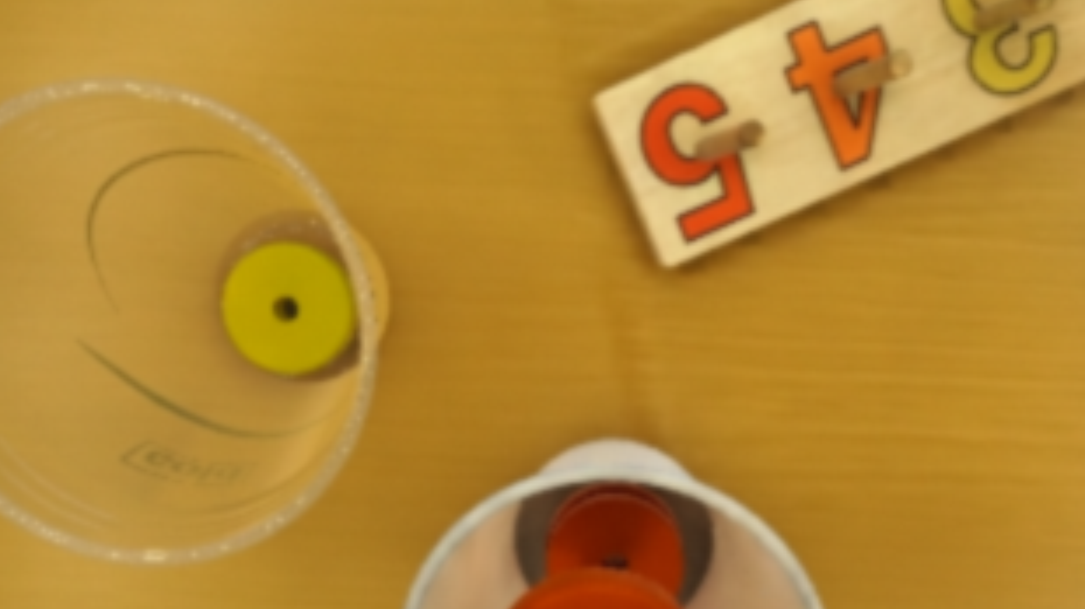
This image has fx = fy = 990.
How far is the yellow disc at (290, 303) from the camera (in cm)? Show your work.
True size ~ 3.8 cm
Edge pixels: (290, 241), (290, 373)
Size in pixels = 373 - 241 = 132 px
Depth = focal length * true size / size in pixels = 990 * 3.8 / 132 = 28.5 cm
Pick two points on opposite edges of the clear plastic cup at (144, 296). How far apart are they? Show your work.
True size ~ 9.4 cm
Edge pixels: (28, 531), (237, 112)
Size in pixels = sqrt((237 - 28)**2 + (531 - 112)**2) = 468 px
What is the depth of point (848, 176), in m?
0.278
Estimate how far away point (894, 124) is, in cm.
27.6
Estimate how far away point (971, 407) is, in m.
0.299
